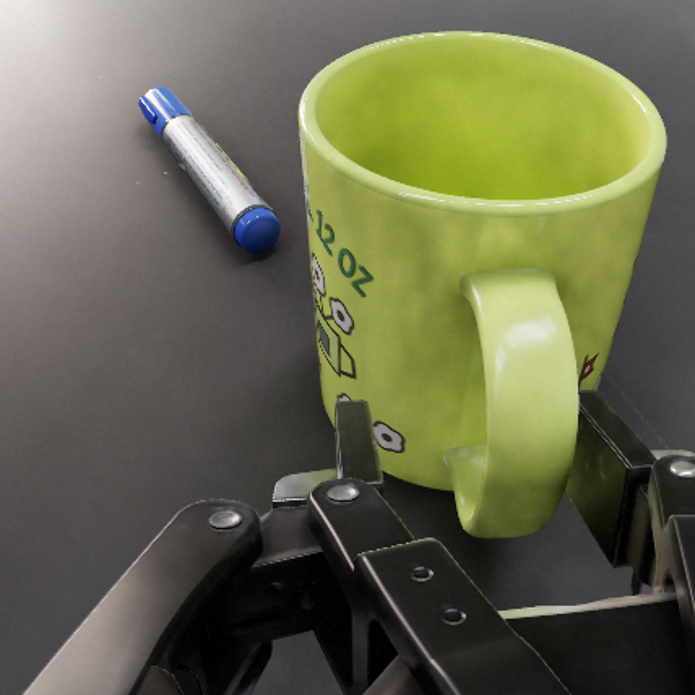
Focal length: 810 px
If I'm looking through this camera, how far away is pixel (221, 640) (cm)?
Approximately 11.8 cm.
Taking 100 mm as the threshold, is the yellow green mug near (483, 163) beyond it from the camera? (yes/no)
Yes.
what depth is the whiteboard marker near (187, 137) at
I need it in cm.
Approximately 32.4 cm.
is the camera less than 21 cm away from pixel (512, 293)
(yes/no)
Yes.
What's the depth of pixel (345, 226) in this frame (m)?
Approximately 0.170 m.
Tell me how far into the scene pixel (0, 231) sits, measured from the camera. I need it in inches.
Approximately 12.3 in.
